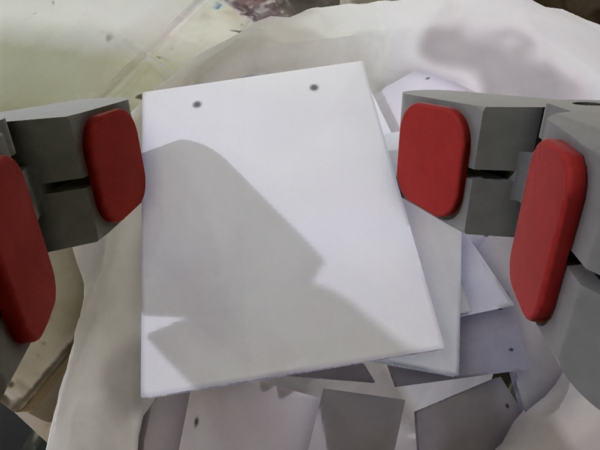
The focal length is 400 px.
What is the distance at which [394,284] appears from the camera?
0.125 metres

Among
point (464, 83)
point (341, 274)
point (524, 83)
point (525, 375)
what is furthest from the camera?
point (464, 83)

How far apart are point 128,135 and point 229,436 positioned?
0.130 m

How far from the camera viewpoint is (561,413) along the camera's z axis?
13.4cm

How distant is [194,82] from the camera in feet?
0.773

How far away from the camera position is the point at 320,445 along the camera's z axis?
0.150m

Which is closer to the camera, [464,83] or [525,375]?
[525,375]

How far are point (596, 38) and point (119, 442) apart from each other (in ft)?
0.986

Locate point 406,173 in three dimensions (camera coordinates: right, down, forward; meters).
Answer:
(0.034, -0.017, 0.129)

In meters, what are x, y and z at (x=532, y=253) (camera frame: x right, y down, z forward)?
(0.041, 0.005, 0.072)

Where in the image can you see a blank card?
[464, 422]

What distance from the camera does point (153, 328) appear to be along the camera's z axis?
12.2cm

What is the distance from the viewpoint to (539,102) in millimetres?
102

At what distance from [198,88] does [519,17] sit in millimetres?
168

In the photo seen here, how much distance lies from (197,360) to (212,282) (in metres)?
0.023

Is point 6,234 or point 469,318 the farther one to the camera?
point 469,318

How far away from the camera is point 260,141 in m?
0.147

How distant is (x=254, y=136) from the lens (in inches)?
5.83
